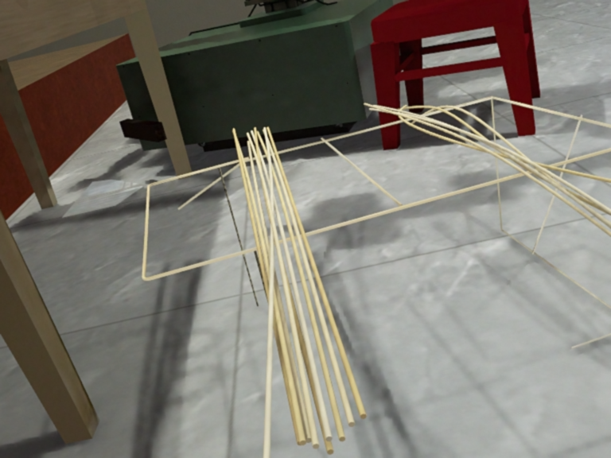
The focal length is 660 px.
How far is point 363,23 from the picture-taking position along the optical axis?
1.34m

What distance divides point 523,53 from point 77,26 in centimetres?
71.7

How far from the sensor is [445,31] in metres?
1.15

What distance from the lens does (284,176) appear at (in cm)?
63.8

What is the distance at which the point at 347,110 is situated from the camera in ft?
4.22

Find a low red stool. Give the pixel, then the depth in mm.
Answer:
[512,44], 1123 mm

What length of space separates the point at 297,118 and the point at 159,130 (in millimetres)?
272

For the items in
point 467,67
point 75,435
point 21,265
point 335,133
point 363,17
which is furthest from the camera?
point 335,133

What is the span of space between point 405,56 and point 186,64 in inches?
17.69

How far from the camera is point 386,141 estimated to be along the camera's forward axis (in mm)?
1269

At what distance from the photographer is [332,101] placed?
128.7 cm

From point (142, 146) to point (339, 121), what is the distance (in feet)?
1.48

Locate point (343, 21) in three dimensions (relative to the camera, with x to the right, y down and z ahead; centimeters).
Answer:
(7.0, -38.6, 122.7)

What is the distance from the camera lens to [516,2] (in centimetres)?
110.9

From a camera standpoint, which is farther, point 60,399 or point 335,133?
point 335,133

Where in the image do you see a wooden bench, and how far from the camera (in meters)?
[39, 26], 0.753 meters

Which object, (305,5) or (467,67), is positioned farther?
(305,5)

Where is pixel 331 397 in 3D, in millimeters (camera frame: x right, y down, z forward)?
(13, 84, 327)

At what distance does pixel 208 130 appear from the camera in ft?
4.55
